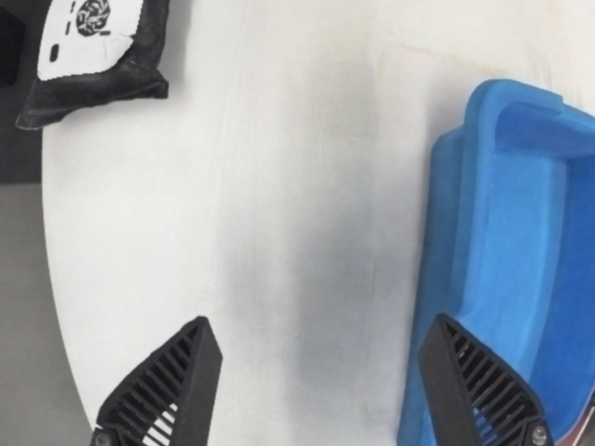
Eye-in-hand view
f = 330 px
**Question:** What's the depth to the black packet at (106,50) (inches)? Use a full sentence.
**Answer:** The camera's distance to the black packet at (106,50) comes out to 5.0 in.

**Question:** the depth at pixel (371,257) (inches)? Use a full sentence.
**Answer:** From the viewpoint of this photo, pixel (371,257) is 8.4 in away.

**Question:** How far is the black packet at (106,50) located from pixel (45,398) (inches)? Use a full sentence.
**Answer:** From the black packet at (106,50) to pixel (45,398) it is 53.4 in.

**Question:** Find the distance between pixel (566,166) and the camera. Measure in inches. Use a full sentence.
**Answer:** Pixel (566,166) is at a depth of 9.8 in.

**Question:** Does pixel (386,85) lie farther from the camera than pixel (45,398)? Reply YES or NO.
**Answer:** NO

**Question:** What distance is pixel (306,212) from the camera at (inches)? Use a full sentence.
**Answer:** The distance between the lens and pixel (306,212) is 7.8 in.

